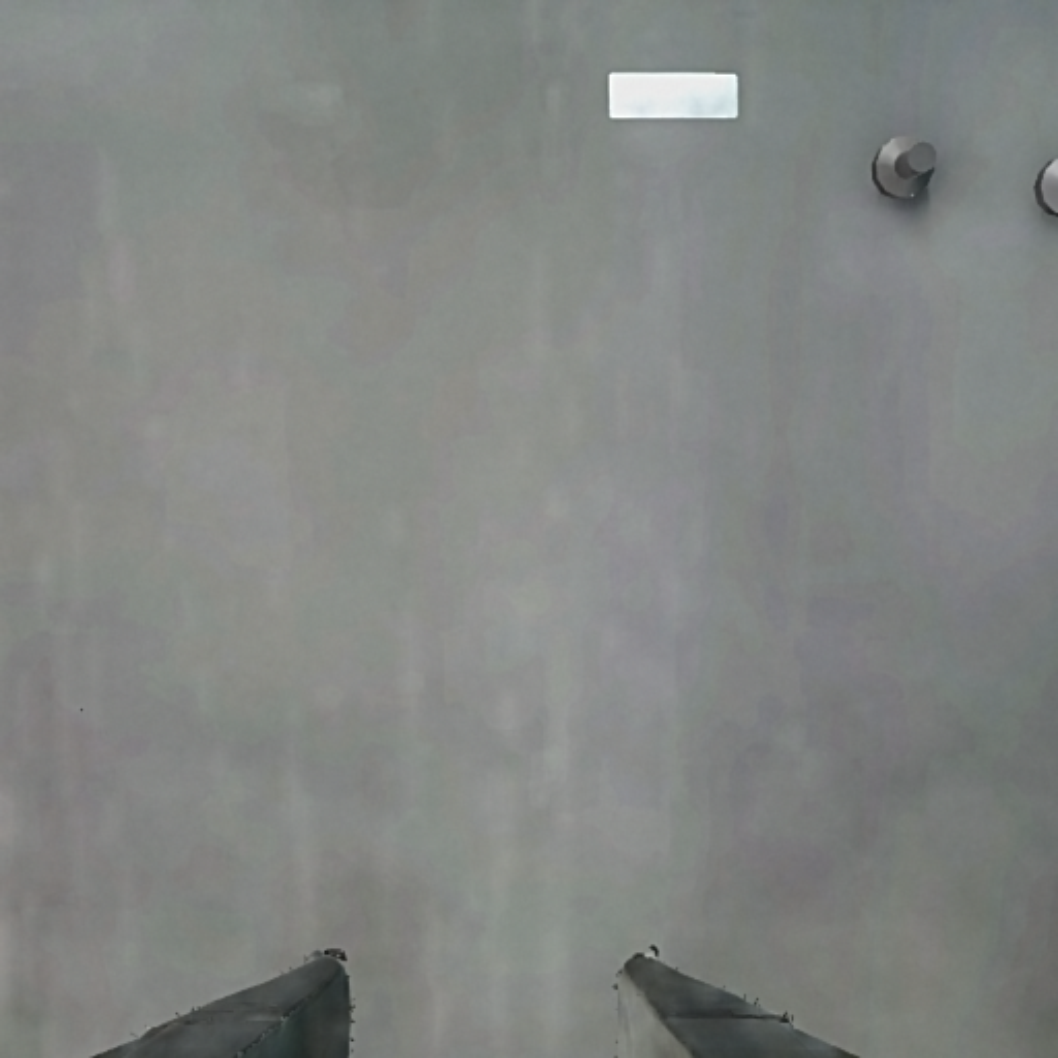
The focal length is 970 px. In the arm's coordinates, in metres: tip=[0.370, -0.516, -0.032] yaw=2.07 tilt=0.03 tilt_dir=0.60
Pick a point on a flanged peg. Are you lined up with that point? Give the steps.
Flanged peg: pixel (895, 164)
Spot straight below the gripper: (496, 833)
Gap right in the picture ~ 0.056 m
Gap up in the picture ~ 0.103 m
Picture right, in the arm's axes = (cos(yaw), sin(yaw)) = (cos(2.07), sin(2.07)) = (-0.479, 0.878)
Picture up, in the arm's axes = (-sin(yaw), cos(yaw)) = (-0.878, -0.479)
Move = gap right * picture right + gap up * picture up = 0.056 * (-0.479, 0.878) + 0.103 * (-0.878, -0.479) = (-0.117, 0.000) m
New position = tip + move = (0.370, -0.516) + (-0.117, 0.000) = (0.253, -0.516) m
Distance to move = sqrt((-0.117)**2 + 0.000**2) = 0.117 m
Lined up (within 0.02 m)? 0.117 >= 0.02, so no
